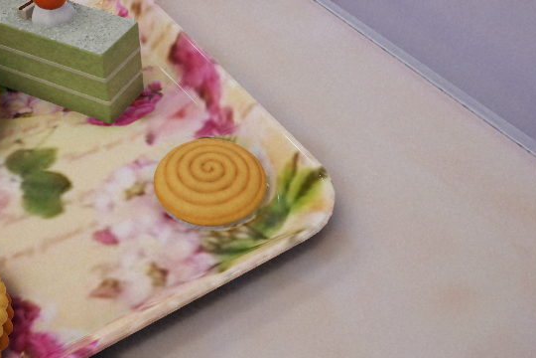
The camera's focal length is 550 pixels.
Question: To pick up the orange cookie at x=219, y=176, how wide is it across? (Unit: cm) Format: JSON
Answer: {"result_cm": 4.2}

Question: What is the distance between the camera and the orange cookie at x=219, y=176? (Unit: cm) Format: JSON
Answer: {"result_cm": 19.8}

